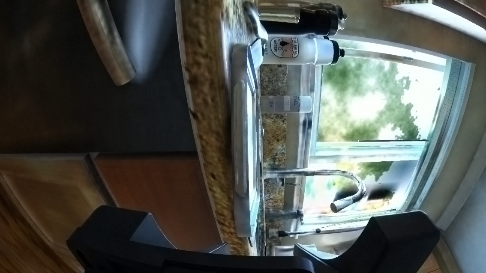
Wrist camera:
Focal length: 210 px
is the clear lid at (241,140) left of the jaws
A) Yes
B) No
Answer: A
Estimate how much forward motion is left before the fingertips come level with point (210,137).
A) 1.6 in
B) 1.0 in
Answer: A
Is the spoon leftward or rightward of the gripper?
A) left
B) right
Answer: A
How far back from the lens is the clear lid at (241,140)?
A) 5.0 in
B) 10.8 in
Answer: A
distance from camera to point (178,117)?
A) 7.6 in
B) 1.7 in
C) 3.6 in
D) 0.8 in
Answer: A
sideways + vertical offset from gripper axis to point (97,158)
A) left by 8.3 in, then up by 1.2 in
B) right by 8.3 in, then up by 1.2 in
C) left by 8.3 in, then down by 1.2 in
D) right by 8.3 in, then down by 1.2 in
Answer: A
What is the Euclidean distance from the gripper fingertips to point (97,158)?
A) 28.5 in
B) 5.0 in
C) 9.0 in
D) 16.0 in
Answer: C
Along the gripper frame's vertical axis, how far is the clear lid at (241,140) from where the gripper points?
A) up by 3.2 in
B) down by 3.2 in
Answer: A
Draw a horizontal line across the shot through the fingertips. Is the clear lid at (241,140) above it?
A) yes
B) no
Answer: A
